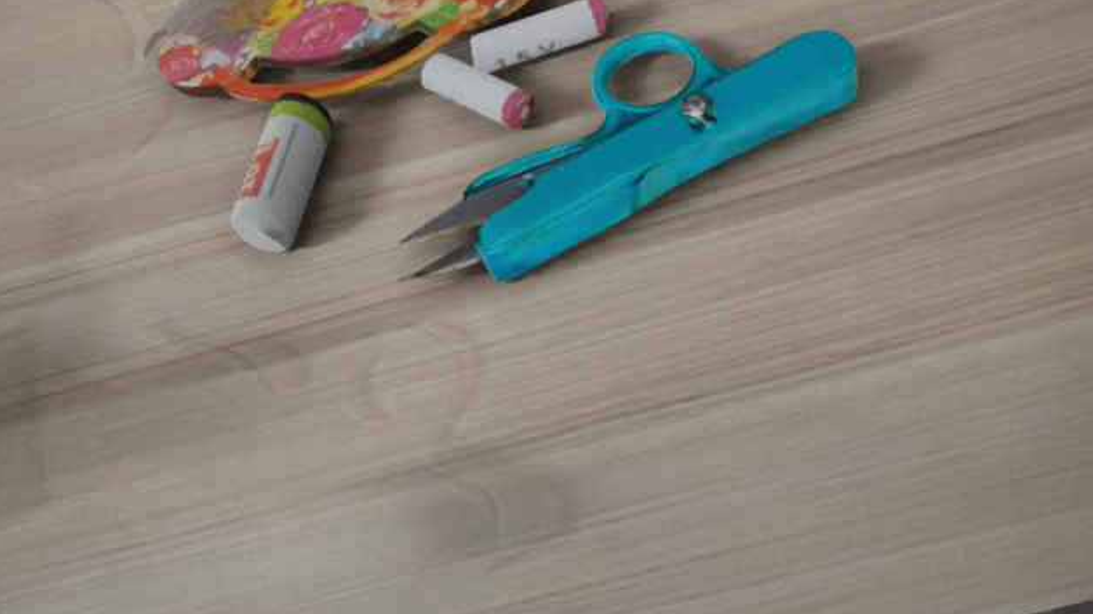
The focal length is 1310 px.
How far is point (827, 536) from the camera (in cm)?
24.8
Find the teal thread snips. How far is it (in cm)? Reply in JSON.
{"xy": [571, 181], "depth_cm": 30.3}
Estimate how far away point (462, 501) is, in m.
0.27
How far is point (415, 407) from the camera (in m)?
0.29
